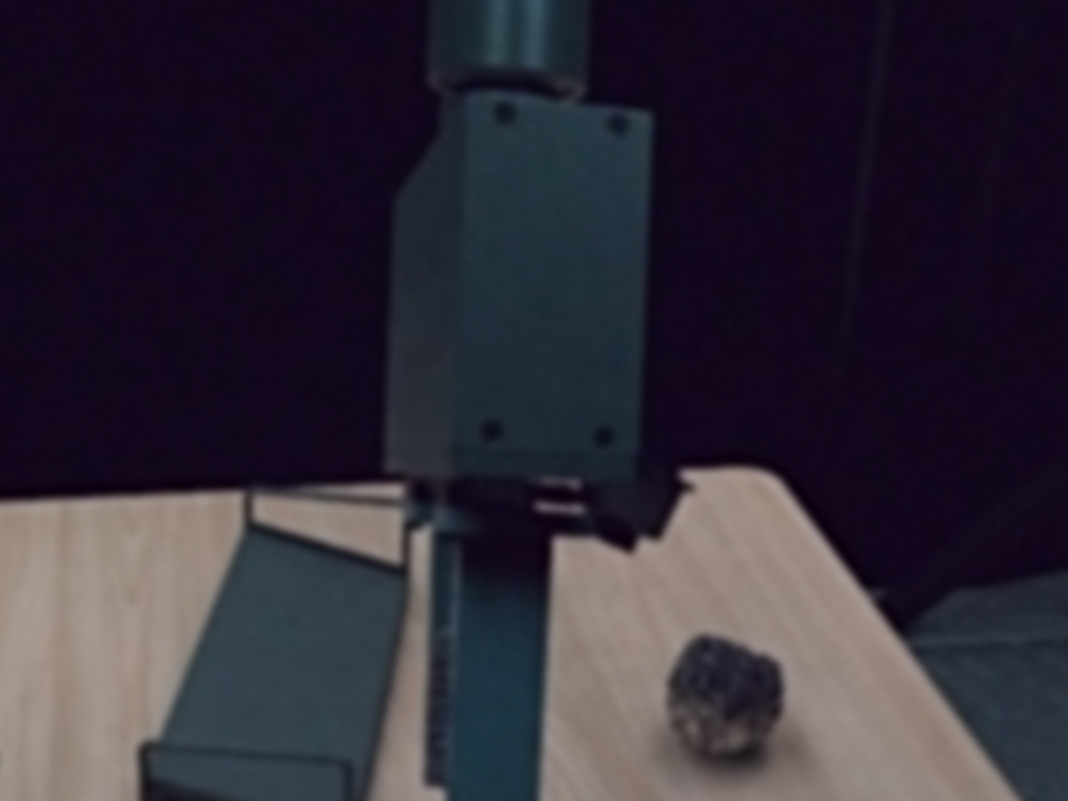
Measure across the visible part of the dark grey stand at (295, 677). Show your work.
True size ≈ 9.7 cm
Endpoints: (193, 656), (388, 696)
Size in pixels = √((388 − 193)² + (696 − 656)²) = 199 px
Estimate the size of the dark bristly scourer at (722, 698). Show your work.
True size ≈ 5.9 cm
Endpoints: (667, 681), (779, 716)
Size in pixels = √((779 − 667)² + (716 − 681)²) = 117 px
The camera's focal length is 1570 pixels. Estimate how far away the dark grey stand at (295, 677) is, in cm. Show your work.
Distance from the camera = focal length × true size / size in pixels = 1570 × 9.7 / 199 = 76.5 cm
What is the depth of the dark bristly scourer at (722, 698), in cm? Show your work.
Distance from the camera = focal length × true size / size in pixels = 1570 × 5.9 / 117 = 79.2 cm
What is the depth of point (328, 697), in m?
0.776
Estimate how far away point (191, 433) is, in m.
1.928
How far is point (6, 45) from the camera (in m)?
1.671
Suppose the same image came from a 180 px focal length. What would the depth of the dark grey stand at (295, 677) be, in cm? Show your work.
Distance from the camera = focal length × true size / size in pixels = 180 × 9.7 / 199 = 8.8 cm
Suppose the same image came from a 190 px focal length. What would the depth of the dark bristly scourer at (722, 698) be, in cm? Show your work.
Distance from the camera = focal length × true size / size in pixels = 190 × 5.9 / 117 = 9.6 cm
